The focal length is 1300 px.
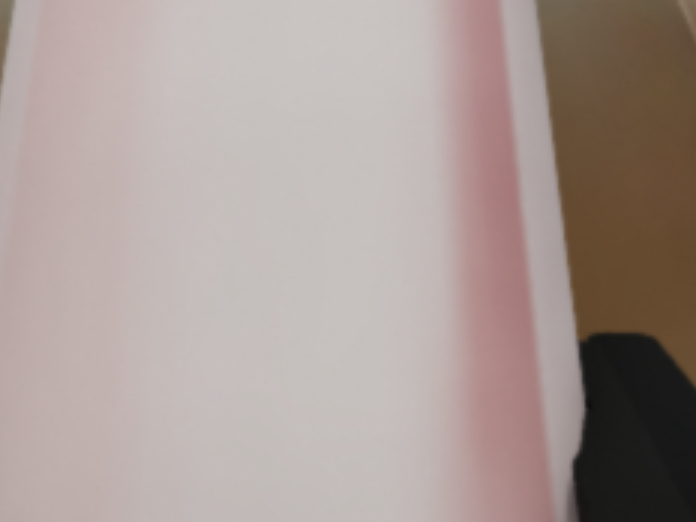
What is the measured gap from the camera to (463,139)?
6.2cm

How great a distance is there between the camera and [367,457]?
0.168 feet

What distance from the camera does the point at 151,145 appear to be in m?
0.06

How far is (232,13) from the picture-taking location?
0.07 m

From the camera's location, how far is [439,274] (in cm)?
5.7

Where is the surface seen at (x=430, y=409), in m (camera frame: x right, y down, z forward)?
(0.003, 0.006, 0.053)

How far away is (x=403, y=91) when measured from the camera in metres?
0.06

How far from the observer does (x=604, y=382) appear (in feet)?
0.21

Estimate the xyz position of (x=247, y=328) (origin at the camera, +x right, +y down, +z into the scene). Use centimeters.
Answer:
(-0.4, 0.3, 5.4)

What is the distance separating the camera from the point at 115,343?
0.178 ft

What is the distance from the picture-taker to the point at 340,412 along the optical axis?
0.05 metres

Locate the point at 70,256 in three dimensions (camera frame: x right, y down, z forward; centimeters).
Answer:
(-1.2, 0.0, 5.7)
